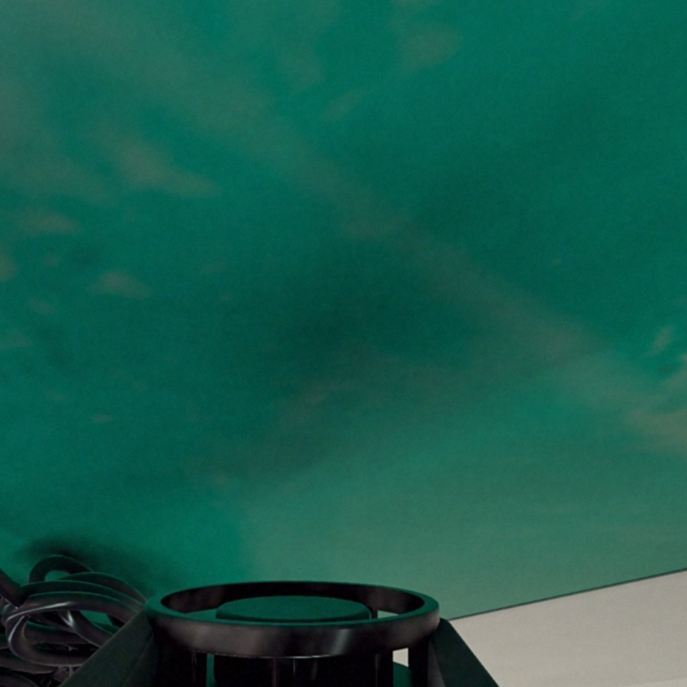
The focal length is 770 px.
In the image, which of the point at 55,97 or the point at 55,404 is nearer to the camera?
the point at 55,97

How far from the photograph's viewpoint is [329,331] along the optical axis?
11.0 cm

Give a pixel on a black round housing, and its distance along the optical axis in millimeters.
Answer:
(273, 683), 83 millimeters

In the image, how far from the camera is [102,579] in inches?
7.54

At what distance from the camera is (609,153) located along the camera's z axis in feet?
0.269

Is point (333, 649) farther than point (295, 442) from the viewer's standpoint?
No

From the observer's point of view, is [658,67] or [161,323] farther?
[161,323]

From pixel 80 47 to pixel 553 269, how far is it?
0.061 m

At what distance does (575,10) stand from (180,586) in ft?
0.639

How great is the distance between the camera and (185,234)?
0.301ft

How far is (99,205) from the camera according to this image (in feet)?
0.287

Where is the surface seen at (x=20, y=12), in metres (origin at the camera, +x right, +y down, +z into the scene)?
(-0.028, -0.029, 0.067)

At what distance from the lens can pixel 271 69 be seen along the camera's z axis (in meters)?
0.072

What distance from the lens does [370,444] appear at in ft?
0.466

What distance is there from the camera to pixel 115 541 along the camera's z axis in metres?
0.187

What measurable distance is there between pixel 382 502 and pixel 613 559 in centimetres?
7.5

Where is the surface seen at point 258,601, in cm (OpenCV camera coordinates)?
(-1.2, 3.6, 10.6)

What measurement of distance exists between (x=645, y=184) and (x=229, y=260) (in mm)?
49
